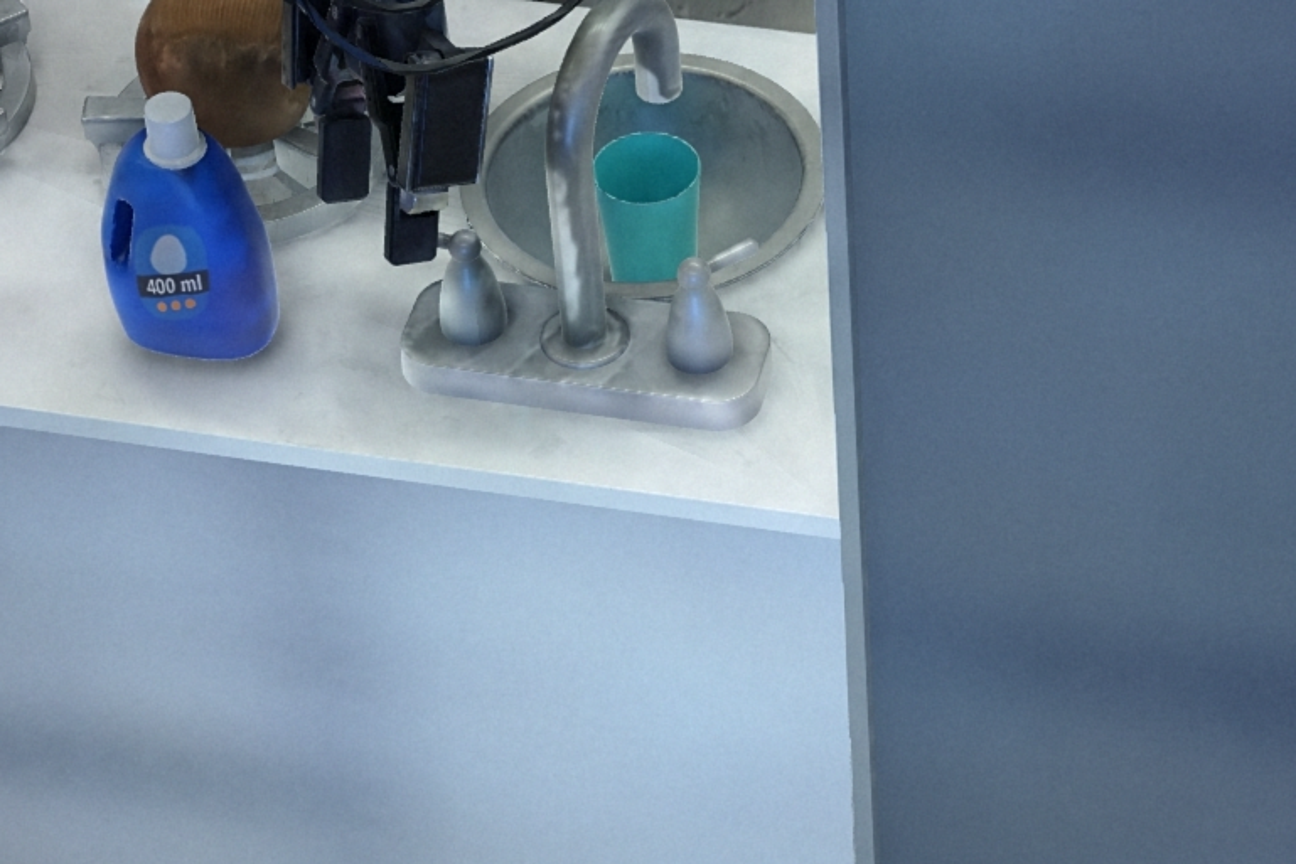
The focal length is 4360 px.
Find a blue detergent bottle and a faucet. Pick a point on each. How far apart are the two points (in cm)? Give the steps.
Blue detergent bottle: at (203, 228), depth ≈ 181.3 cm
Faucet: at (545, 374), depth ≈ 183.7 cm
Offset across the image ≈ 15.3 cm
Depth offset = 183.7 - 181.3 = 2.4 cm
Distance = √(offset across the image² + depth offset²) = √(15.3² + 2.4²) = 15.5 cm
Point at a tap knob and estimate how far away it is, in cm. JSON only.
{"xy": [477, 295], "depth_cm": 183.5}
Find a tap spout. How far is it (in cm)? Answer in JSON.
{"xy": [648, 21], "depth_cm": 179.2}
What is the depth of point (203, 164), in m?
1.807
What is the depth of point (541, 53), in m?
2.009
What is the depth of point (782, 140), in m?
1.974
